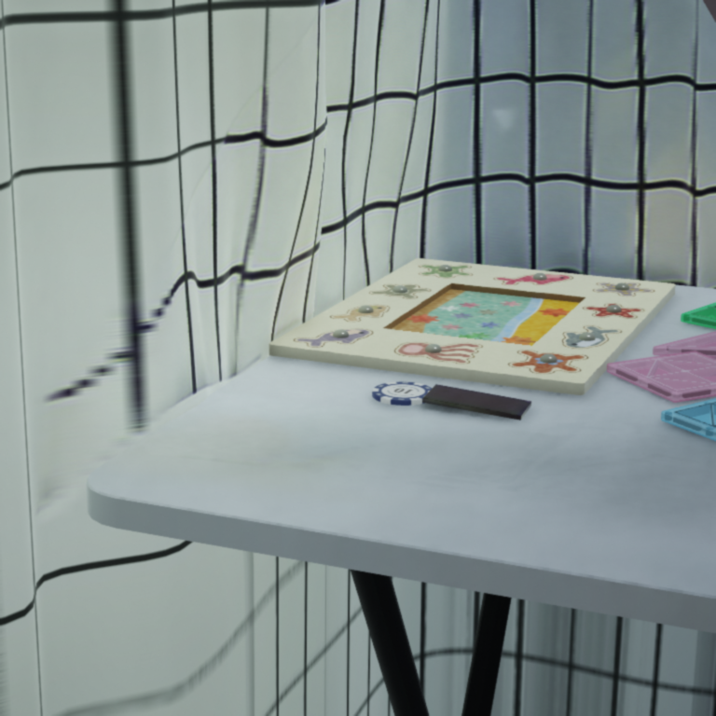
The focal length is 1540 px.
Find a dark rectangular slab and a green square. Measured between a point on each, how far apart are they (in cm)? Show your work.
Dark rectangular slab: pixel (504, 410), depth ≈ 94.1 cm
Green square: pixel (699, 318), depth ≈ 114.8 cm
Gap in the image plane ≈ 17.6 cm
Depth gap = 114.8 − 94.1 = 20.7 cm
Total distance = √(gap in the image plane² + depth gap²) = √(17.6² + 20.7²) = 27.2 cm
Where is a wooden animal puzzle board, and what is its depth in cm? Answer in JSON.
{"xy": [417, 320], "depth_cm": 114.6}
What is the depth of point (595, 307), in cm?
116.8
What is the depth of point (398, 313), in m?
1.144
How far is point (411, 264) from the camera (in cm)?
130.1
